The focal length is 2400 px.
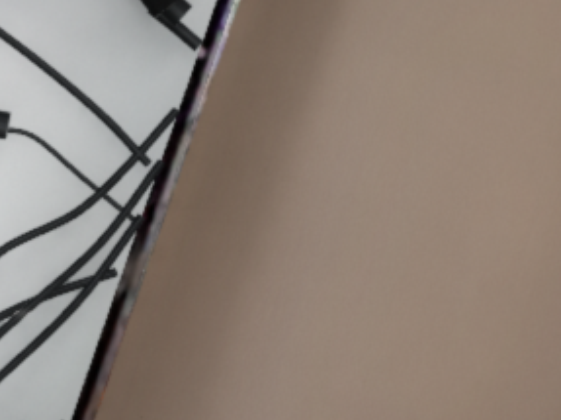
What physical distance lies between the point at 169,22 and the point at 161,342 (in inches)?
7.62

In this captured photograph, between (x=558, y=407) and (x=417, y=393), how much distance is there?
87mm

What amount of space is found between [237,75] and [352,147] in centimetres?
8.4

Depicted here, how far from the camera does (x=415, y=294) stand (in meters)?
1.459

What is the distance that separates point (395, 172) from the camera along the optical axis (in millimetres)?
1464

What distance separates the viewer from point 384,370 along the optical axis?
4.771 ft

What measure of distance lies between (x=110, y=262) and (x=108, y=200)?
38 mm

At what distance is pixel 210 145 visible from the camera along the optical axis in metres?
1.445

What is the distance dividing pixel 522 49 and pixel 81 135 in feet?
0.908

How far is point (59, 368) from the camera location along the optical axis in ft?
4.712

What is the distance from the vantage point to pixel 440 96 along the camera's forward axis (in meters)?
1.470

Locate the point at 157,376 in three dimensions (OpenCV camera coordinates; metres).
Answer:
(-0.074, 0.099, 1.436)

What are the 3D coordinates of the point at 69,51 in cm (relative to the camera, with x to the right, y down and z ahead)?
(-12.8, -9.6, 145.1)

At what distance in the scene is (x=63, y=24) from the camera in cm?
145.2

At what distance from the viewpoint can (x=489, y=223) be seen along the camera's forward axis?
1467 millimetres

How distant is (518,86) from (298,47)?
139mm

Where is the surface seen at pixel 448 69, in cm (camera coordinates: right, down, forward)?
(10.3, -8.6, 147.2)

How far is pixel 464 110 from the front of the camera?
147.1cm
